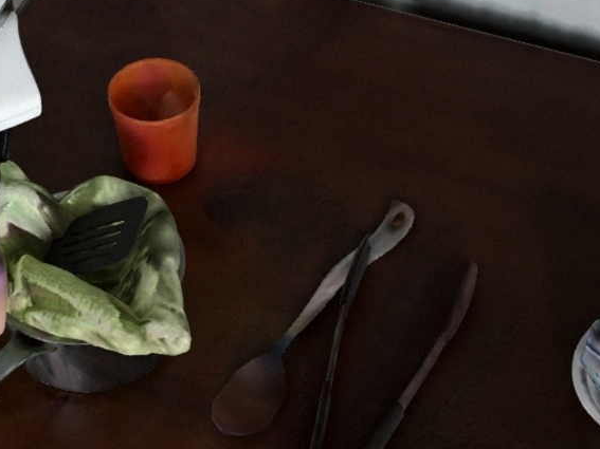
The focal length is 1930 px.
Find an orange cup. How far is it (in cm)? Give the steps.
Position in the image: (153, 105)
Edges: (153, 58), (153, 183)
Size in pixels = 183 - 58 = 125 px
True size ≈ 10.6 cm
Distance from the camera = focal length * true size / size in pixels = 1930 * 10.6 / 125 = 163.7 cm
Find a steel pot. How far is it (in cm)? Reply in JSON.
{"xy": [84, 374], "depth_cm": 145.8}
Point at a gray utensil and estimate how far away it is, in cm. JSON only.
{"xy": [259, 396], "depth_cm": 146.3}
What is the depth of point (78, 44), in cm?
177.1
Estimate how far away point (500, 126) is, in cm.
165.4
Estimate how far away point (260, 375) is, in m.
1.470
